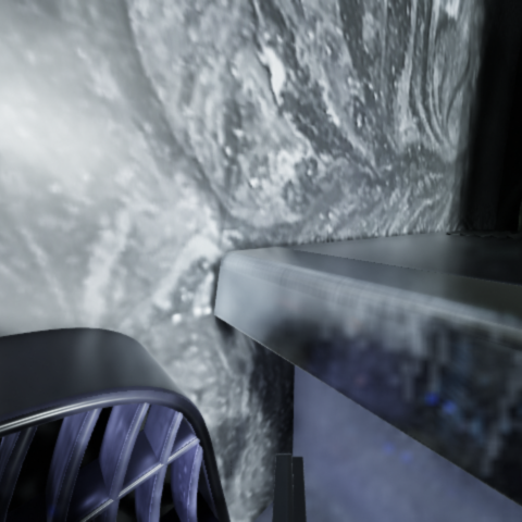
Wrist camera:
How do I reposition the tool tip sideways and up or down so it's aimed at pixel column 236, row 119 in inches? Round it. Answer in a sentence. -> The horizontal and vertical correction to target pixel column 236, row 119 is 1 in left and 6 in up.
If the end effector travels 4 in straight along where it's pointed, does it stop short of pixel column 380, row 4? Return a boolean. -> False
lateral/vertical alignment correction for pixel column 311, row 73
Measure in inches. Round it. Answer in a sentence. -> Lining the jaws up with pixel column 311, row 73 requires a translation of 0 in right and 7 in up.
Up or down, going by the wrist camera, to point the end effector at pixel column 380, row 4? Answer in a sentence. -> In the wrist camera frame, the gripper points at pixel column 380, row 4 by going up.
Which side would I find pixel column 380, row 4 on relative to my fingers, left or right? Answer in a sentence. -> Compared with the jaws, pixel column 380, row 4 is off to the right.
